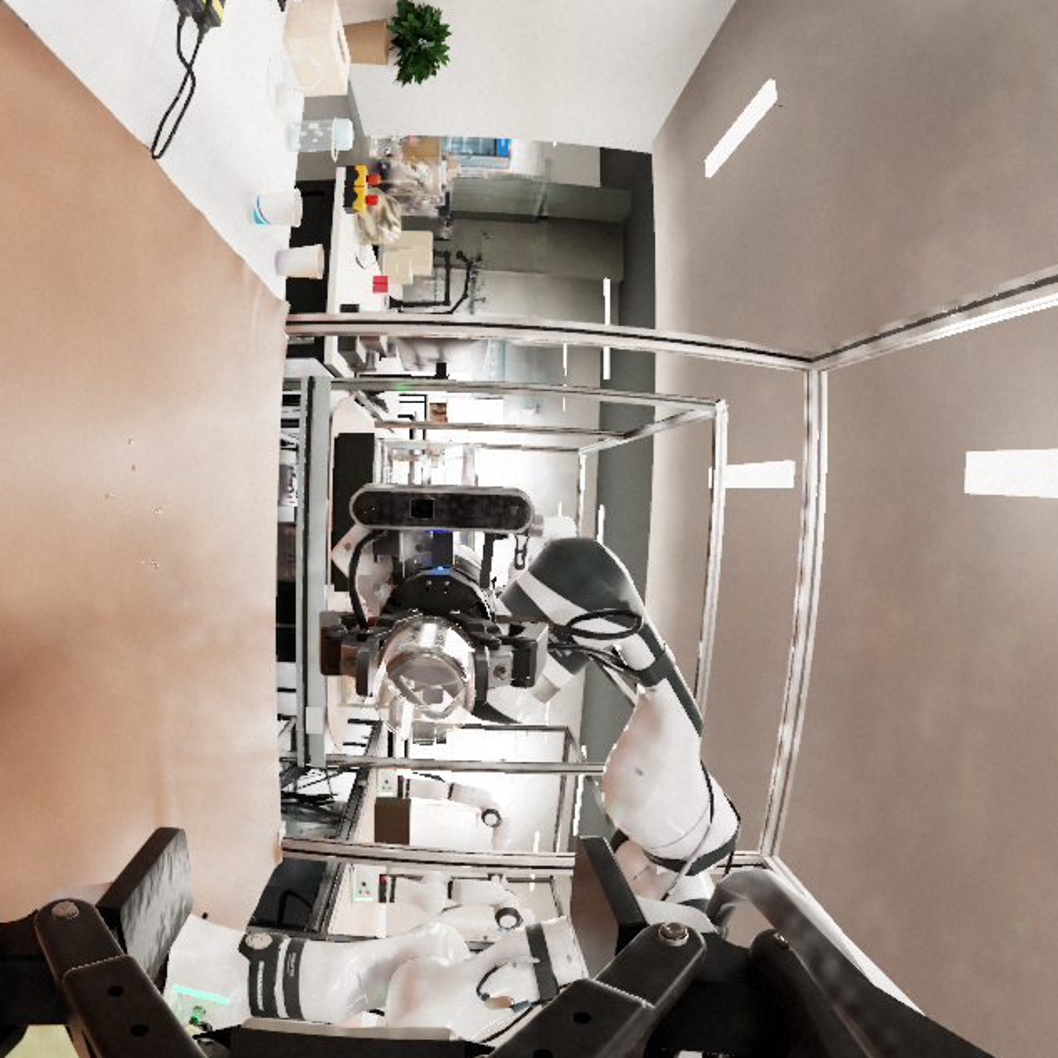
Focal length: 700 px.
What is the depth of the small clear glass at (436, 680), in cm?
29.4
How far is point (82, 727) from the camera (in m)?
0.630
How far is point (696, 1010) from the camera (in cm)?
9.5
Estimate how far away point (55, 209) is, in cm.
48.7
